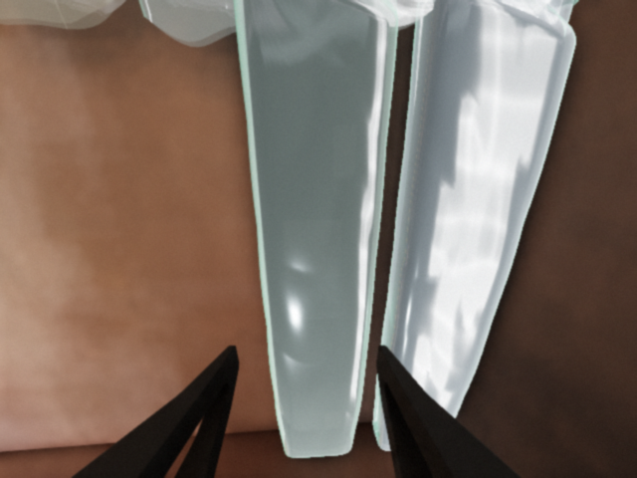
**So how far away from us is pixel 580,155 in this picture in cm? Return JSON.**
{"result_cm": 9.7}

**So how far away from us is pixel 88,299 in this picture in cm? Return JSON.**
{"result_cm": 14.7}

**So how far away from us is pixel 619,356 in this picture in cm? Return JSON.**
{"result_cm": 8.6}

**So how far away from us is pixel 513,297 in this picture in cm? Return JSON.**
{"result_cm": 12.9}

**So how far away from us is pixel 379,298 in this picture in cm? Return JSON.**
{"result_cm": 15.9}

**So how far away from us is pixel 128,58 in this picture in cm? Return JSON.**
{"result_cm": 10.4}

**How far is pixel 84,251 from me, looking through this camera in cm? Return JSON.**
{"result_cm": 13.5}

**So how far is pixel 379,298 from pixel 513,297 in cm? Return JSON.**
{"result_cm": 6.9}

